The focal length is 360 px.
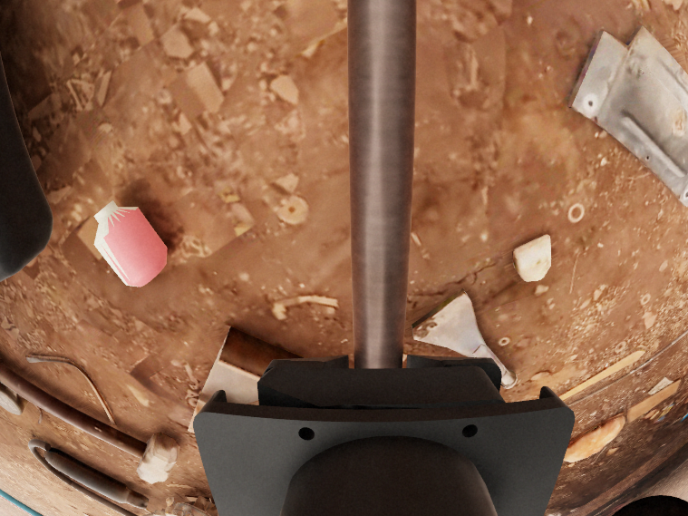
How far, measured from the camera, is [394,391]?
9.5 centimetres

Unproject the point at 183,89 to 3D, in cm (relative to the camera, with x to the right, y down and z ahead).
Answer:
(-10.4, -10.8, 19.8)

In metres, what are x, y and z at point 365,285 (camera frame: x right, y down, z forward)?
(0.008, 0.011, 0.139)

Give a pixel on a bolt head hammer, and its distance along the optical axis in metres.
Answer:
(388,78), 0.104 metres

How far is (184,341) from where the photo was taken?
0.296 meters

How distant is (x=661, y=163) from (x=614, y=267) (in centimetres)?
10.7

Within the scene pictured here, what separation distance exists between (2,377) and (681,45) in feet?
2.661

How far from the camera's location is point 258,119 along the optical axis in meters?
0.210

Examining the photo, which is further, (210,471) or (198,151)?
(198,151)

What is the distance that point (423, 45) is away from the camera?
18.8cm

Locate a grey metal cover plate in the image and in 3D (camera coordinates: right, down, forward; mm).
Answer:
(661, 101), at (230, -119, 172)

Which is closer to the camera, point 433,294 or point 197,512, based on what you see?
point 433,294

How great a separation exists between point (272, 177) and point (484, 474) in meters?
0.205

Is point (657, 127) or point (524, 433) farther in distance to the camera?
point (657, 127)

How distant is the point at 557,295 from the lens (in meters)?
0.278

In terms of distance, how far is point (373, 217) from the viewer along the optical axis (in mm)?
126

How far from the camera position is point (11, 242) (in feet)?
0.479

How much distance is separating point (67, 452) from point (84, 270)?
0.451 m

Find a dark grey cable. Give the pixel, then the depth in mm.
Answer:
[33,445], 409 mm

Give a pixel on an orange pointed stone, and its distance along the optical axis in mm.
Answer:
(605, 432), 377 mm

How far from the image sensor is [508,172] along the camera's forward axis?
0.744 feet

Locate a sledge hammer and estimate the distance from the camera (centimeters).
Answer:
(162, 452), 34.5 centimeters

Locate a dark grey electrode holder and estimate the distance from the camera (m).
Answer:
[116,494], 0.431 m
